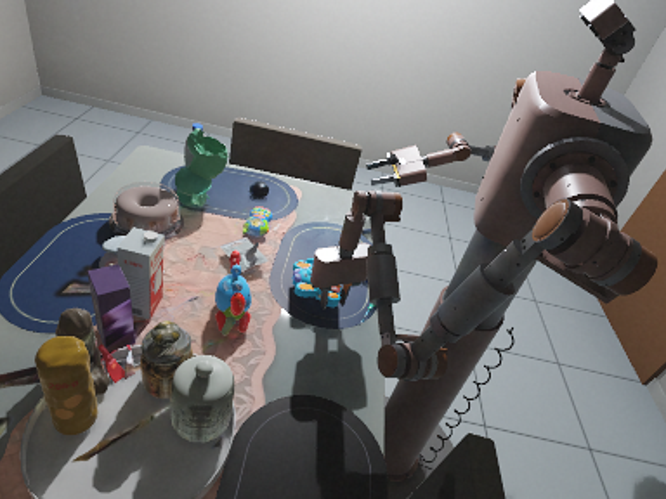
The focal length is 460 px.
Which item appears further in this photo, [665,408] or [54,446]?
[665,408]

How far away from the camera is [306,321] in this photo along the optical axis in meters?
1.146

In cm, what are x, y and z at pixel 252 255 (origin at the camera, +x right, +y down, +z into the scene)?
(-21.8, 1.7, 124.6)

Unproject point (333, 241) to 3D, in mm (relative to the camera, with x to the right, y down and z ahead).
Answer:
(2, -24, 1427)

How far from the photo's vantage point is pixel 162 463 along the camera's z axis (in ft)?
2.639

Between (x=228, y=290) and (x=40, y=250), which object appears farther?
(x=40, y=250)

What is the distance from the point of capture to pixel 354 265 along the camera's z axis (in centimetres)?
105.8

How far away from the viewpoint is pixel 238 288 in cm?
101.6

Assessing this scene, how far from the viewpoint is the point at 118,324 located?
0.930 metres

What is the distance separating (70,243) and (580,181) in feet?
3.812

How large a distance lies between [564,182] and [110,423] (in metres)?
0.894

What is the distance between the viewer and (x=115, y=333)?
3.080ft

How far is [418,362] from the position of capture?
33.62 inches

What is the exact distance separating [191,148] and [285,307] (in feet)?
1.760

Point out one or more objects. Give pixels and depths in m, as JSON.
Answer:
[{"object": "purple carton", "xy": [113, 286], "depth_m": 0.880}, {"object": "cake container", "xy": [139, 212], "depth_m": 1.195}, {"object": "yellow packet", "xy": [66, 413], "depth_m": 0.760}]

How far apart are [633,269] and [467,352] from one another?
65.9cm

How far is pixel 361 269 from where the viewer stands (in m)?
1.077

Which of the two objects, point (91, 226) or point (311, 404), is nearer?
point (311, 404)
